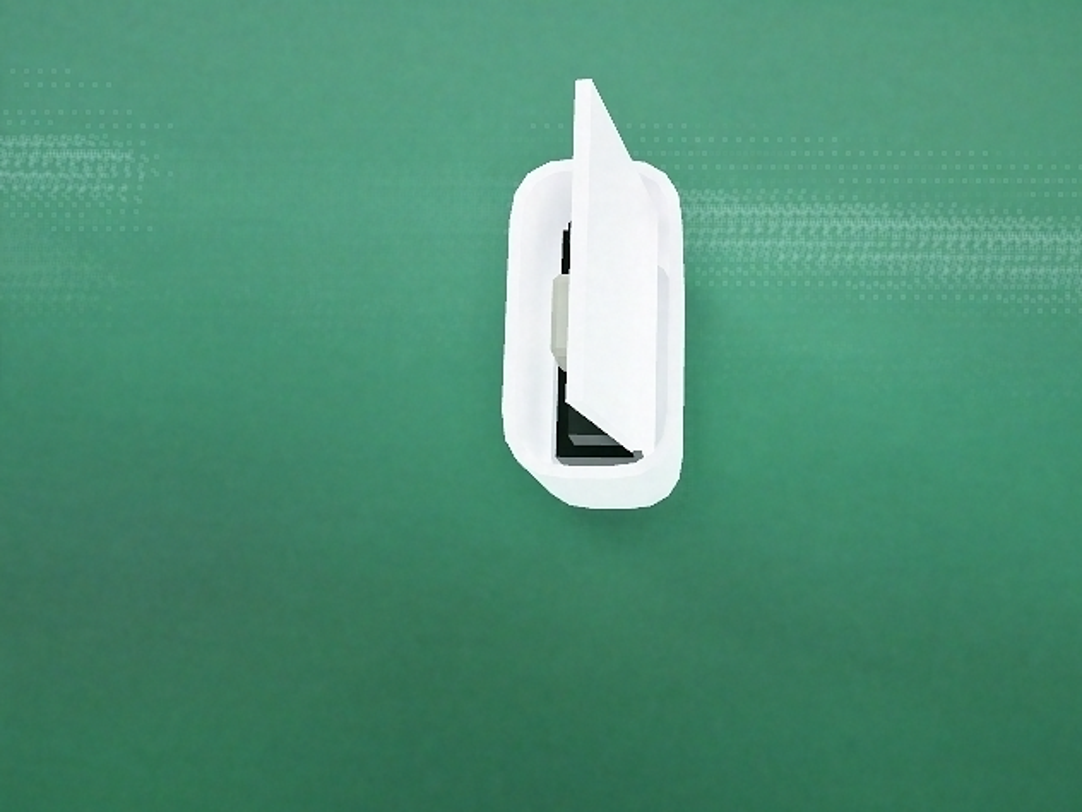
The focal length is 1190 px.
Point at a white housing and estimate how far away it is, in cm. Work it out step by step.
Pixel: (560, 329)
Edges: (506, 292), (684, 295)
Apparent size = sqrt((684 - 506)**2 + (295 - 292)**2) = 178 px
Physical size ~ 2.7 cm
Distance = focal length * physical size / apparent size = 1190 * 2.7 / 178 = 18.1 cm
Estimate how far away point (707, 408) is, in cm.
22.3
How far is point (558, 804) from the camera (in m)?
0.21
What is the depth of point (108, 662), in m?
0.22
